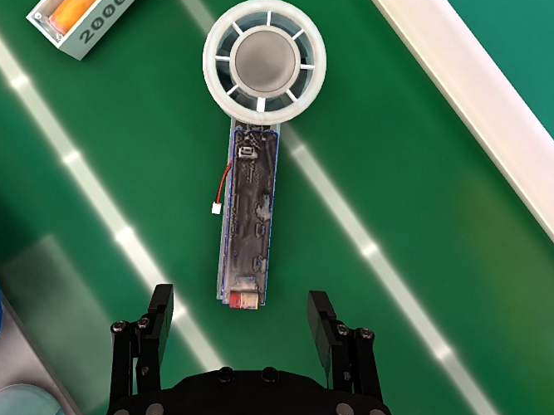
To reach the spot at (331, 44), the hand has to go right.
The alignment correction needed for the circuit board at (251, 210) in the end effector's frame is 6 mm right and 44 mm up.
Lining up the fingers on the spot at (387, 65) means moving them 101 mm right and 115 mm up.
